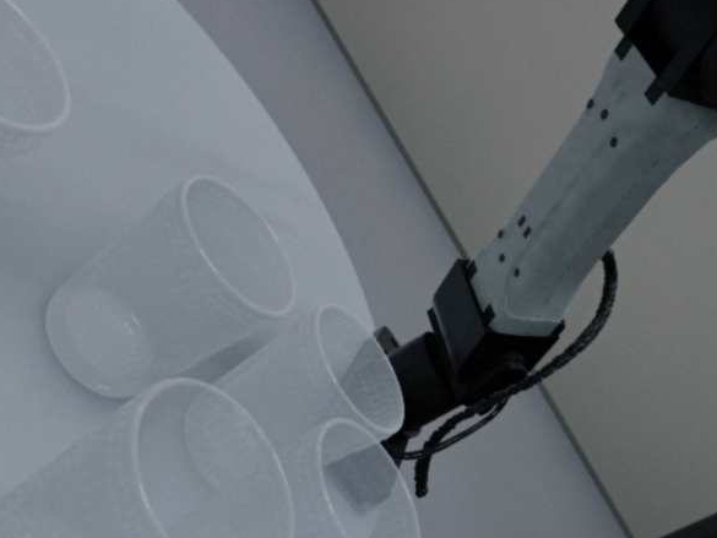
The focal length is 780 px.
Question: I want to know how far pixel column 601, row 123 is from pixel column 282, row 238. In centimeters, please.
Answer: 32.0

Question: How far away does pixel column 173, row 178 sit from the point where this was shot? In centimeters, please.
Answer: 57.2

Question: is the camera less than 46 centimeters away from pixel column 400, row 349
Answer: no

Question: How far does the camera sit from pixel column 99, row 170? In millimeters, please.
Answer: 500

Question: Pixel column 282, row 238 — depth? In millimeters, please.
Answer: 674

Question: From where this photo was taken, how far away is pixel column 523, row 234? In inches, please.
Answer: 19.1

